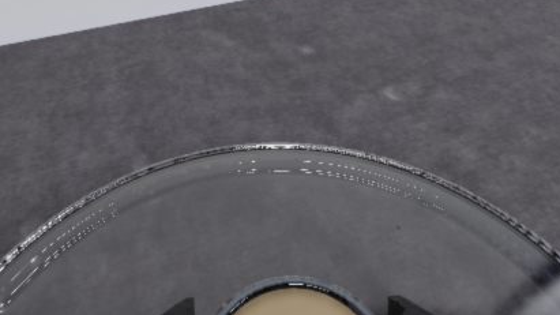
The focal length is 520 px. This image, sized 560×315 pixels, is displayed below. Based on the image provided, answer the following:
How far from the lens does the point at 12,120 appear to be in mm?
320

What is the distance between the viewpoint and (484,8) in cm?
42.1

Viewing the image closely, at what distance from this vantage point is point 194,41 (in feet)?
1.25

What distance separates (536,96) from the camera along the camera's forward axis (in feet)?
1.14

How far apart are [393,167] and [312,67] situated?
0.520 ft

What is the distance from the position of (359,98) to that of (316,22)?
0.309 feet

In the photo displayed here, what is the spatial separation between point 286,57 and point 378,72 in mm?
66

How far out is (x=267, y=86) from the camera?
13.69 inches

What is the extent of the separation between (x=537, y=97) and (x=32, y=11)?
369mm

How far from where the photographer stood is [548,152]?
0.31 meters

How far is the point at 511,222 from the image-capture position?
20.2 cm

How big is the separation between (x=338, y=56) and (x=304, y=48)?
0.03 meters

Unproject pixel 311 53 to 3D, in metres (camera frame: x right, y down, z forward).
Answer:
(0.023, -0.076, 0.374)

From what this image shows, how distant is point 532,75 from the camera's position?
36.2 cm

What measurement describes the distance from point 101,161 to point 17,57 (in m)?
0.13

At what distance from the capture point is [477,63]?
0.37m

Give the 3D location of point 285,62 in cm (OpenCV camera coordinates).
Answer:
(0.4, -6.9, 36.7)

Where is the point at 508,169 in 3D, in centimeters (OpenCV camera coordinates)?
(13.1, 0.7, 30.2)
